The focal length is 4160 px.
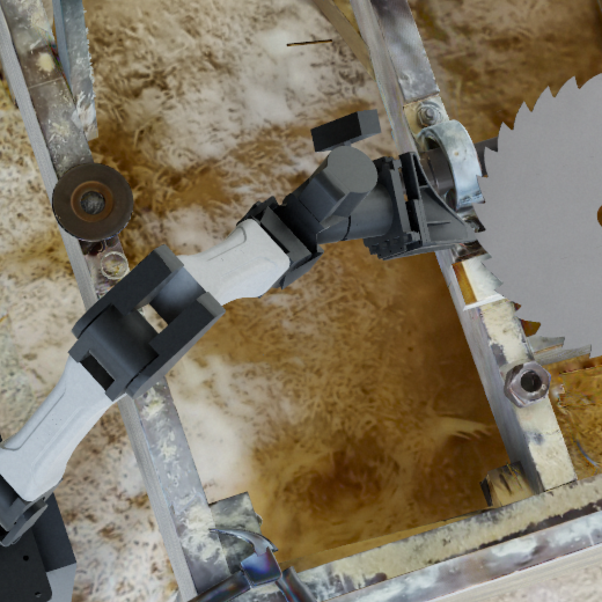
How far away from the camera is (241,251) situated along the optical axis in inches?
162.67

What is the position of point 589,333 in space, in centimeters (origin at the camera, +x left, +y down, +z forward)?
(-30.6, 3.5, 440.5)

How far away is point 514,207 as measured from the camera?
4.402 m

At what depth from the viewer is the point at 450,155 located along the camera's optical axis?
4.394 metres

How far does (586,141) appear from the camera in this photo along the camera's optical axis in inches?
174.39

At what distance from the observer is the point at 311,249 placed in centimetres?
424.8

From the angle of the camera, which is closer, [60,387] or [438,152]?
[60,387]

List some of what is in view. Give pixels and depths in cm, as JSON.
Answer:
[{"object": "dark nut", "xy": [518, 371], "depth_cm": 437.6}, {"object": "dark flange", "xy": [65, 204], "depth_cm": 440.4}]

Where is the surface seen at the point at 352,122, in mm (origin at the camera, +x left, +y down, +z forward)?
(-53, -184, 4289)

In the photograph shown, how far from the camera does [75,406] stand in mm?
4081

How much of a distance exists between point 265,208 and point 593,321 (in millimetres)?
404

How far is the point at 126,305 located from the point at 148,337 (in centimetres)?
3.8

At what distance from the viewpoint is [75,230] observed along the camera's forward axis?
439.8cm

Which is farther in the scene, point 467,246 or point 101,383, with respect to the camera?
point 467,246

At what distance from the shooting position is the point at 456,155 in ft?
14.416

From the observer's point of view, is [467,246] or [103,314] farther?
[467,246]

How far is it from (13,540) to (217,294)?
15.07 inches

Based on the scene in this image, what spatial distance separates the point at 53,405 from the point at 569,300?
61.7 cm
